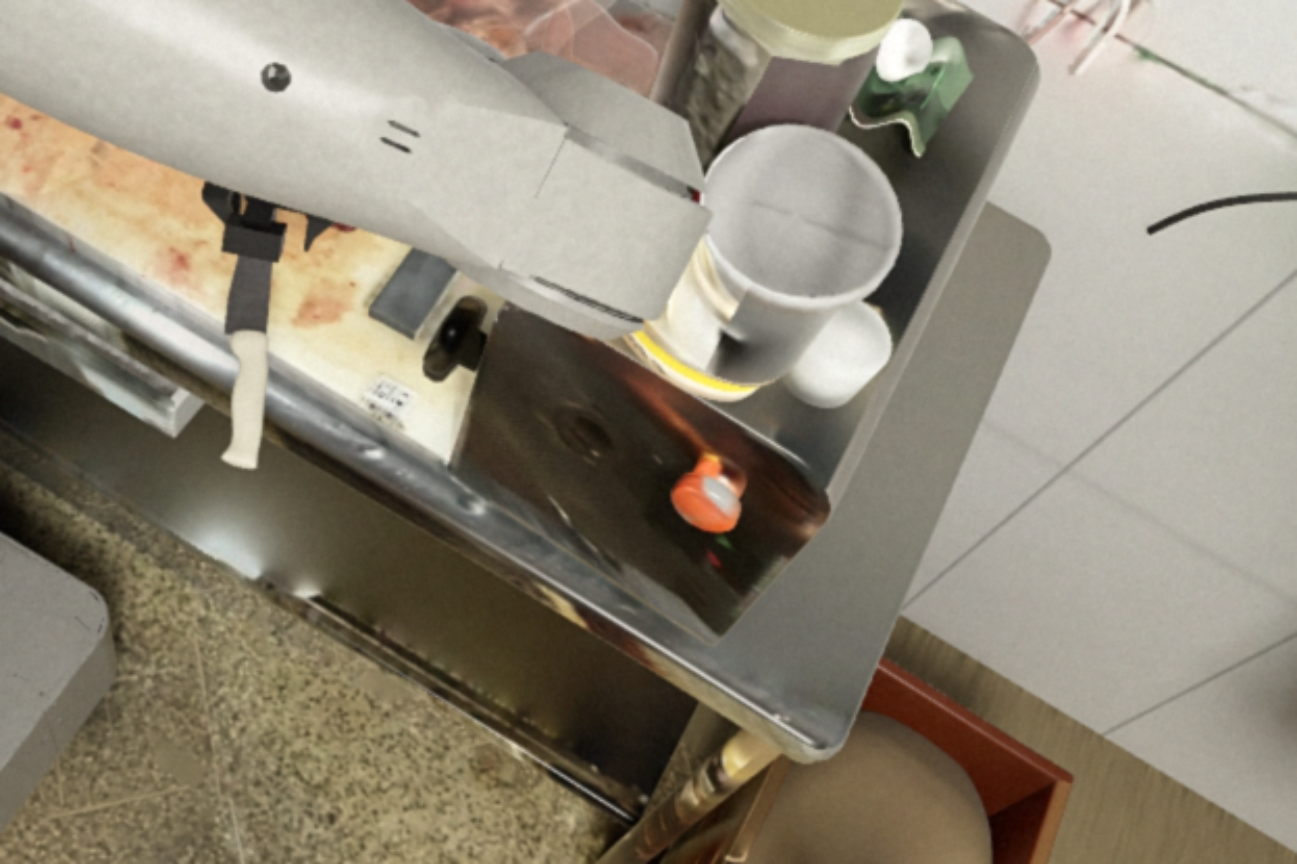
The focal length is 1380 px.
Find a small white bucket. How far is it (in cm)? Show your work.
Location: (733, 300)
Opposite edges: (676, 342), (864, 154)
Apparent span = √((864 − 676)² + (342 − 154)²) = 266 px
True span ≈ 15.9 cm
Distance from the camera = focal length × true span ÷ apparent span = 1380 × 15.9 ÷ 266 = 82.5 cm
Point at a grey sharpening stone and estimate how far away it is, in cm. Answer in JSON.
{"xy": [417, 290], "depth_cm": 123.0}
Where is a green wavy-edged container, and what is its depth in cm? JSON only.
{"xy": [902, 96], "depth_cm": 103.9}
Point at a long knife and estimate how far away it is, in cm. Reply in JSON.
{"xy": [250, 350], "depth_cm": 116.6}
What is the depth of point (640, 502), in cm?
102.1
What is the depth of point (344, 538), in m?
1.816
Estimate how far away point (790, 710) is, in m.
1.133
